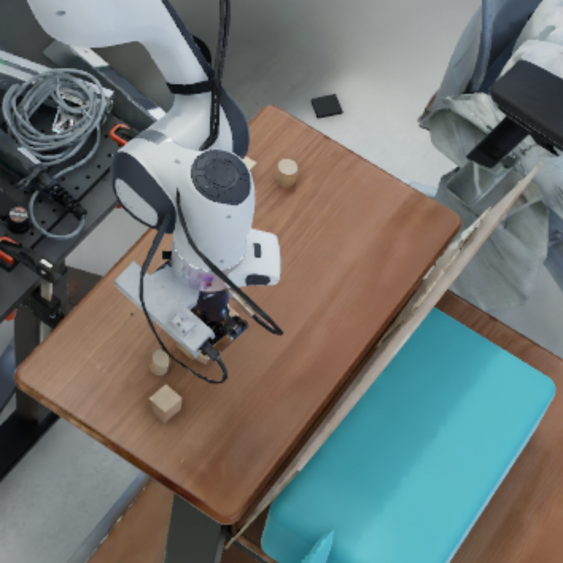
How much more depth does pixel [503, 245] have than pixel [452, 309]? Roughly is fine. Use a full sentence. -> From the camera, pixel [503, 245] is more distant than pixel [452, 309] by 0.4 meters.
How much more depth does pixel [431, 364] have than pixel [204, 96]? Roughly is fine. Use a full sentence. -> From the camera, pixel [431, 364] is more distant than pixel [204, 96] by 0.3 meters.
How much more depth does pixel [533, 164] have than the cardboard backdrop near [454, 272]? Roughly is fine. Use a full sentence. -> From the camera, pixel [533, 164] is more distant than the cardboard backdrop near [454, 272] by 0.5 meters.
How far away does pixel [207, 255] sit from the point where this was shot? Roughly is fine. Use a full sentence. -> The camera is separated from pixel [207, 255] by 1.8 meters.
